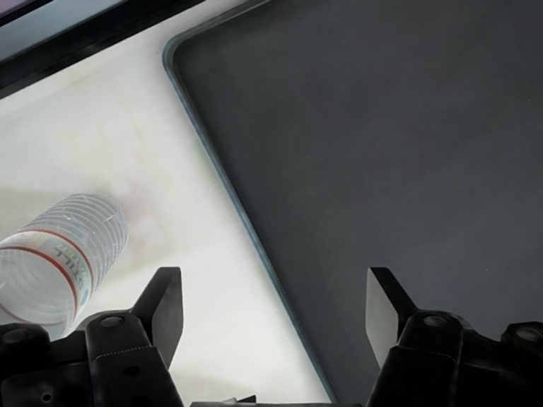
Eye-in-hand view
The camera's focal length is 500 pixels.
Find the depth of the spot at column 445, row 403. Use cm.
Around 7.6 cm.
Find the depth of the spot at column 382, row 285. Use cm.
Around 13.8 cm.
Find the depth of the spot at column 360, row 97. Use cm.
Around 37.2 cm.
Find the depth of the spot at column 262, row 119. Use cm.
Around 37.3 cm.
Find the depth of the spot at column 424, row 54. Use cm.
Around 36.6 cm.
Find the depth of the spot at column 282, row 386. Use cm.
Around 43.8 cm.
